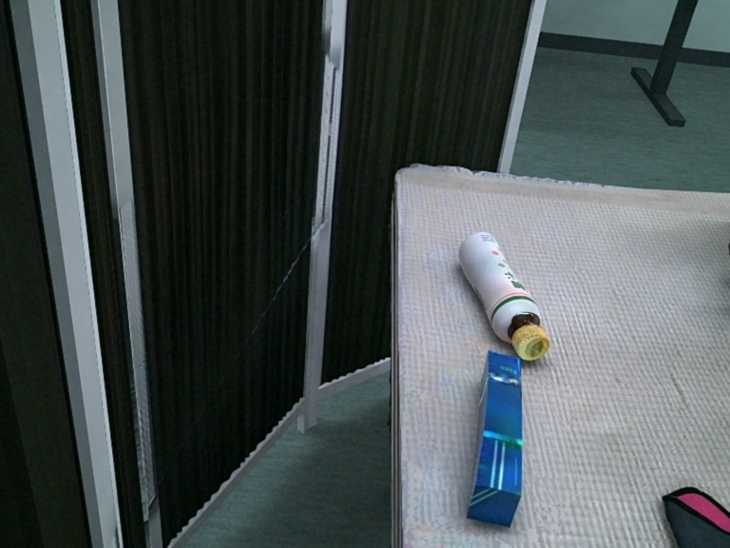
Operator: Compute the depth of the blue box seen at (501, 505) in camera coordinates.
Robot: 0.73m.
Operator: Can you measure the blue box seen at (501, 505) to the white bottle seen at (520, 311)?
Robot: 0.28m.
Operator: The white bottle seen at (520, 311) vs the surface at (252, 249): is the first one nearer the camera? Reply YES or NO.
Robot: YES.
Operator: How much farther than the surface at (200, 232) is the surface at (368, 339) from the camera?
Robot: 0.64m.
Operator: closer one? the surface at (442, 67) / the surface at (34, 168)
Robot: The surface at (34, 168).
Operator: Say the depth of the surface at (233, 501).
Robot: 1.58m.
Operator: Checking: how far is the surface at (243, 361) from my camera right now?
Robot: 1.37m.
